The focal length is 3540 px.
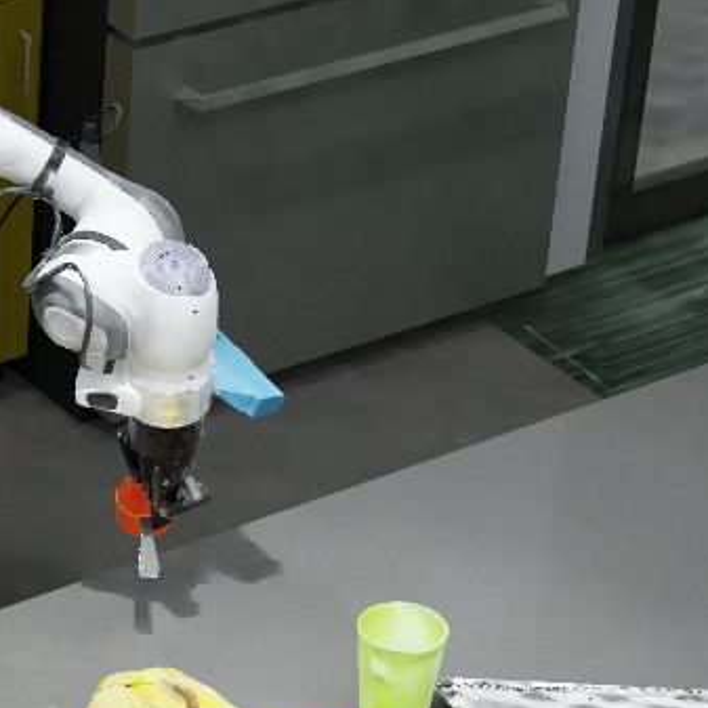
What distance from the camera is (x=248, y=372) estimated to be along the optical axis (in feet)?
11.356

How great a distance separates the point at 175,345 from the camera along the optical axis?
3322mm

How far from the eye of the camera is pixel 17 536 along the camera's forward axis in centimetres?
536.3

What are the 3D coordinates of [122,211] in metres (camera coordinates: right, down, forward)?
(-0.222, -0.137, 3.397)

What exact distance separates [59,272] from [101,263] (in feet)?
0.143

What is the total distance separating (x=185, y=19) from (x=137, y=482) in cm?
186.3

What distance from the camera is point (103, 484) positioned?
18.082 ft

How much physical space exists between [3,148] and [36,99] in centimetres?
207.0

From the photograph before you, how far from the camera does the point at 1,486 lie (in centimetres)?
548.1

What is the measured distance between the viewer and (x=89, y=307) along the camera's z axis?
328.1 centimetres

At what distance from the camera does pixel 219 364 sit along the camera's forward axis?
11.359 feet

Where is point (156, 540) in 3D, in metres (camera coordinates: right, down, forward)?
(-0.300, 0.284, 5.385)

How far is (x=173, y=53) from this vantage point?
5.299m

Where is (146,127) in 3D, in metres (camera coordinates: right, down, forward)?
(-0.313, -0.342, 5.331)

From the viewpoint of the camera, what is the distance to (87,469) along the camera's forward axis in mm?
5544

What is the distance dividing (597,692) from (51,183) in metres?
0.733
